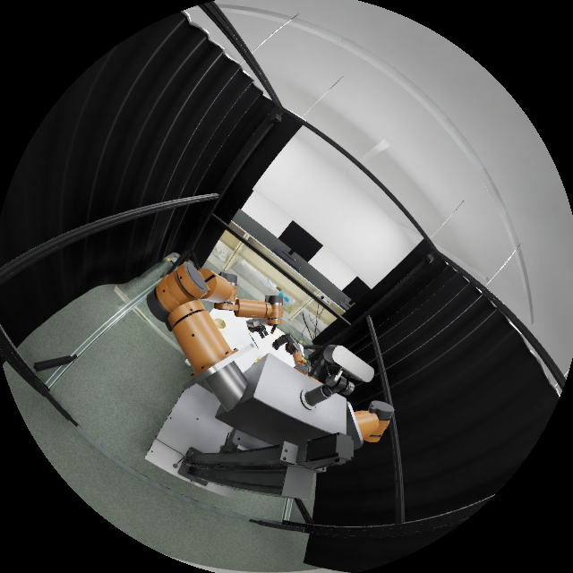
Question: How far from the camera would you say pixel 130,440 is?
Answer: 0.78 metres

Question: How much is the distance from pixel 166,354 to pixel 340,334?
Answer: 1.86 metres

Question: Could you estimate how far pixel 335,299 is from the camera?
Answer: 2.83 metres

